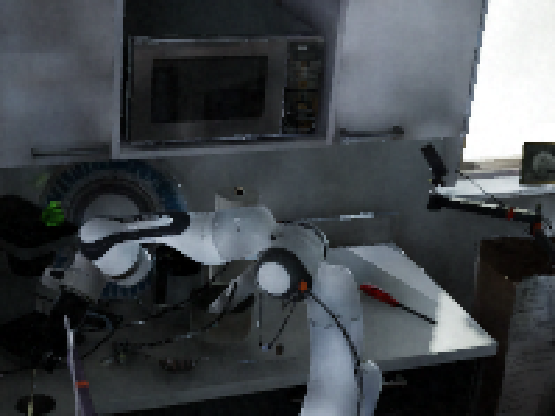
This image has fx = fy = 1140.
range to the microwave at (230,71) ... 2.79 meters
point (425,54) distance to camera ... 2.97 meters
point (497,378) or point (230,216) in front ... point (230,216)
